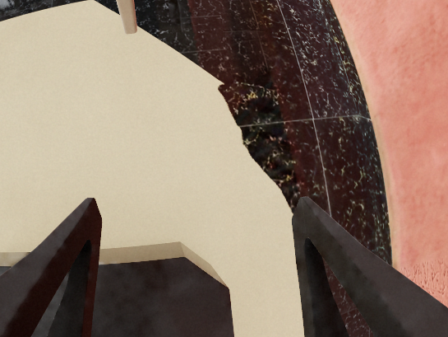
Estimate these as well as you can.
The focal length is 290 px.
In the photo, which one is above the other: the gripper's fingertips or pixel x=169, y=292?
In the photo, the gripper's fingertips are above pixel x=169, y=292.
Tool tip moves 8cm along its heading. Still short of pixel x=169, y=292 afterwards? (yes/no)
Yes.
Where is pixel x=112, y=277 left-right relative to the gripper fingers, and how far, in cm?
Estimate: 11.9cm left.
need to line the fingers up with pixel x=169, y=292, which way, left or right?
Left, that's it.
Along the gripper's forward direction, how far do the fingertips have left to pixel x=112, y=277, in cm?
Pixel x=112, y=277: 12.0cm.
